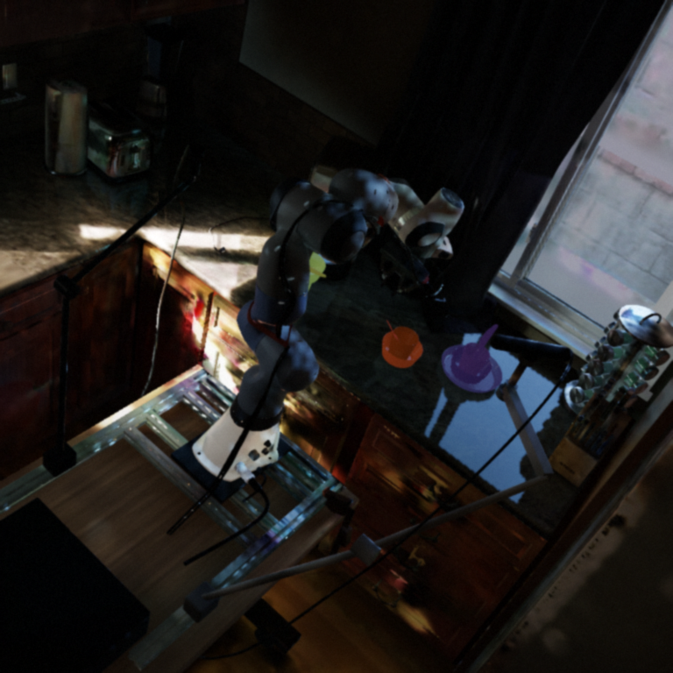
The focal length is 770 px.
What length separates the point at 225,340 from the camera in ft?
7.76

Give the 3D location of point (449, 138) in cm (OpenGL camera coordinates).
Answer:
(32.9, 57.9, -223.2)

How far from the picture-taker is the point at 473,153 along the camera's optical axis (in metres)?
2.16

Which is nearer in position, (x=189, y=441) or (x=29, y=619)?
(x=29, y=619)

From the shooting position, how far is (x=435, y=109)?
7.207 feet

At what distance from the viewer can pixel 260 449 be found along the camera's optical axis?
186.7cm

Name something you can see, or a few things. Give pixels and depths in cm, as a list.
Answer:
- toaster (111, 152): 240.0 cm
- paper towel roll (72, 143): 237.2 cm

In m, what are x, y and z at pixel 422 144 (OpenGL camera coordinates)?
(0.256, 0.570, -2.268)

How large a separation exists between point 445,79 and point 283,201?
867 mm

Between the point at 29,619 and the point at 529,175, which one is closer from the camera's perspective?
the point at 29,619

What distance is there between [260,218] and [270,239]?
1042 millimetres

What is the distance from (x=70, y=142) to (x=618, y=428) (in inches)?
70.75

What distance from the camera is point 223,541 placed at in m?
1.69

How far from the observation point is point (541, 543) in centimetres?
193.4

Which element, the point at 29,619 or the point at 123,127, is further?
the point at 123,127

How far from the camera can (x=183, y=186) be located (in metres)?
1.97

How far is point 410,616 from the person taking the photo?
243.3 cm

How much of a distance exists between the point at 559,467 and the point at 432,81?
3.748 feet
